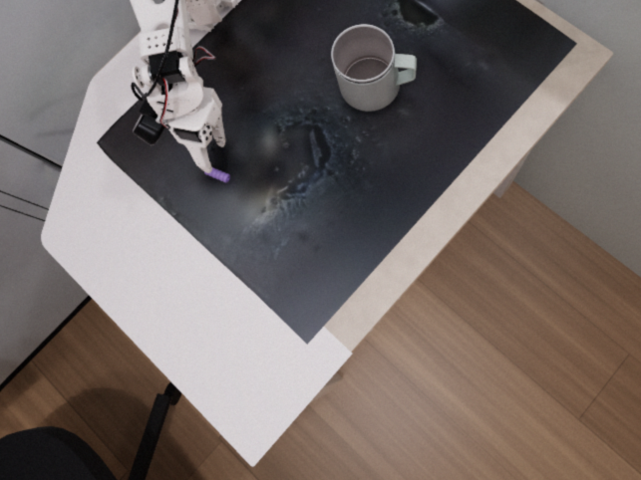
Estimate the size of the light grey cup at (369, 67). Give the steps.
Real size ≈ 12.3 cm
Edge pixels: (338, 36), (396, 95)
Size in the image = √((396 - 338)² + (95 - 36)²) = 83 px
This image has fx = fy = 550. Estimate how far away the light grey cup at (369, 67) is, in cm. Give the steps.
Depth = focal length · real size / size in the image = 550 · 12.3 / 83 = 81.5 cm
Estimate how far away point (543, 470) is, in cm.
136.2
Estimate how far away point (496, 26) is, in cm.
85.6
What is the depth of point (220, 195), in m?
0.812
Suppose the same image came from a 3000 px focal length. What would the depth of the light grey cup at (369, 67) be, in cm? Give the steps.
Depth = focal length · real size / size in the image = 3000 · 12.3 / 83 = 444.6 cm
